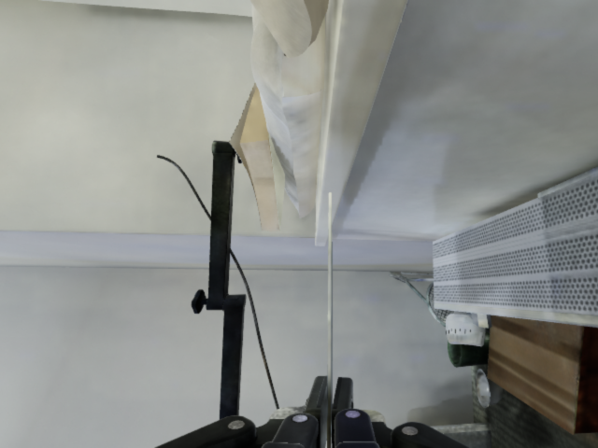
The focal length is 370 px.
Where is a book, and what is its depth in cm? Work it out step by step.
Pixel: (267, 194)
Opposite edges: (242, 112), (279, 231)
Size in the image = sqrt((279 - 242)^2 + (231 - 112)^2) = 125 px
Physical size: about 15.6 cm
Distance = focal length * physical size / size in the image = 370 * 15.6 / 125 = 46.2 cm
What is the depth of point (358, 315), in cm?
169.4
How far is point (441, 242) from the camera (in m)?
0.599
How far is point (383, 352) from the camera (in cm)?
167.5
